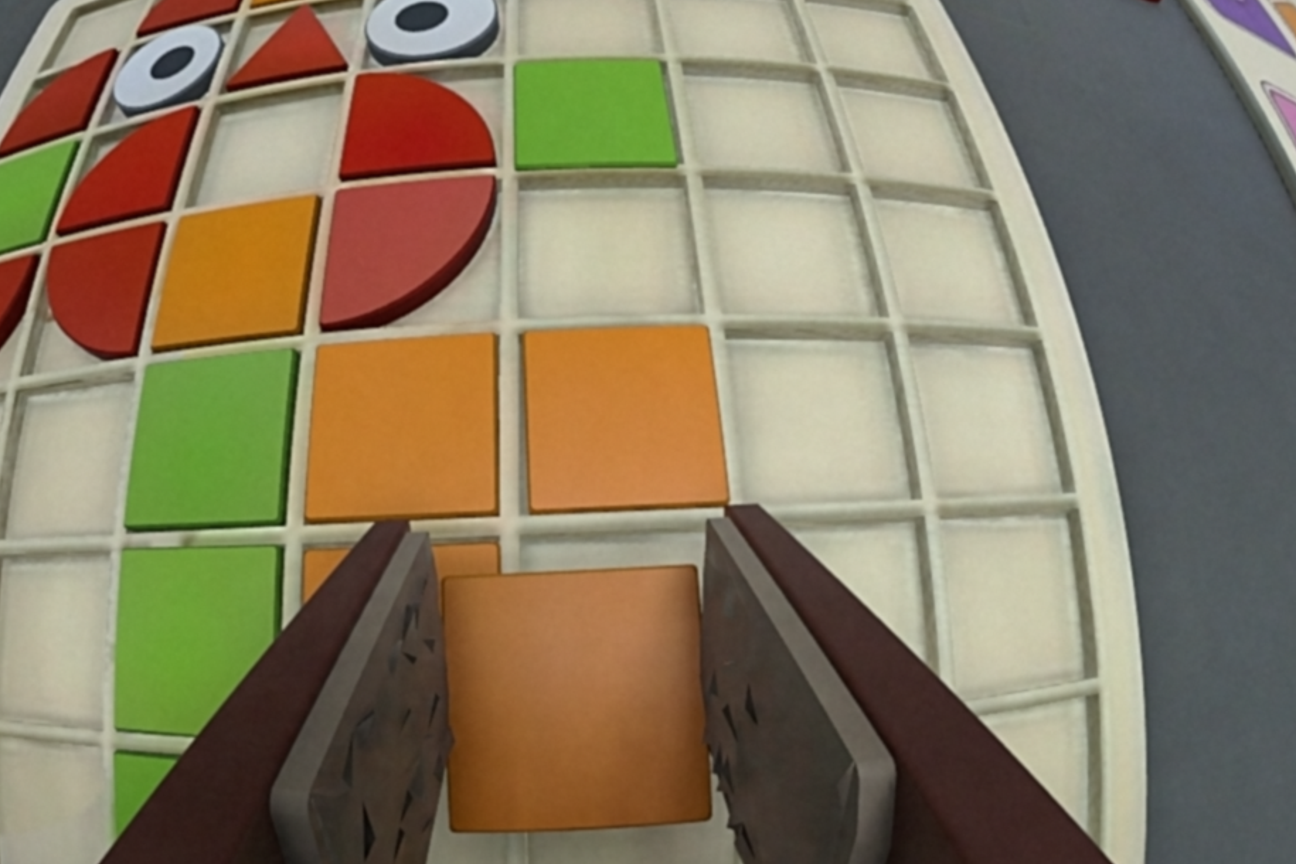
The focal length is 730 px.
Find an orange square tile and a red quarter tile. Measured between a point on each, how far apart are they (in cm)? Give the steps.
Orange square tile: pixel (612, 680), depth ≈ 7.0 cm
Red quarter tile: pixel (429, 232), depth ≈ 10.3 cm
Gap in the image plane ≈ 6.3 cm
Depth gap = 10.3 - 7.0 = 3.3 cm
Distance = √(gap in the image plane² + depth gap²) = √(6.3² + 3.3²) = 7.1 cm
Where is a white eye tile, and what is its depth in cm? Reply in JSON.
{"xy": [445, 6], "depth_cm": 11.6}
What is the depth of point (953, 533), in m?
0.10
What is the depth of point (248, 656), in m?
0.09
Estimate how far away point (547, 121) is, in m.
0.11
